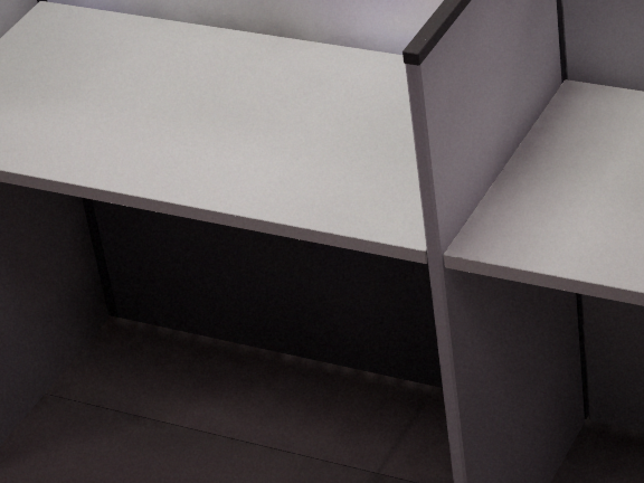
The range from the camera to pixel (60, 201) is 4.19m.
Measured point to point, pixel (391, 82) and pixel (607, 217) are 0.54m apart.
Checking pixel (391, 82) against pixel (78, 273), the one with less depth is pixel (391, 82).
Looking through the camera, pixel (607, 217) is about 3.25m away.
